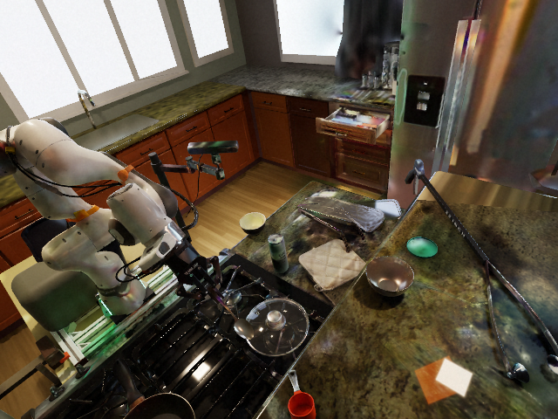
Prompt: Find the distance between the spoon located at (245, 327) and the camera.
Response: 79.8 centimeters

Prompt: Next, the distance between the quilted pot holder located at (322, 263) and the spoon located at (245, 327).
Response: 48.0 centimeters

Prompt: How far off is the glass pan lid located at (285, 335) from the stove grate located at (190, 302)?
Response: 38.4 centimeters

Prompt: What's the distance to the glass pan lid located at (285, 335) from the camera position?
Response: 90.6 centimeters

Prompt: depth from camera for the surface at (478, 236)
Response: 99.2 centimeters

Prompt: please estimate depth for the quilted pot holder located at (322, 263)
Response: 120.1 centimeters

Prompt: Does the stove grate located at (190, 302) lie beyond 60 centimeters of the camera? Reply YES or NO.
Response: YES

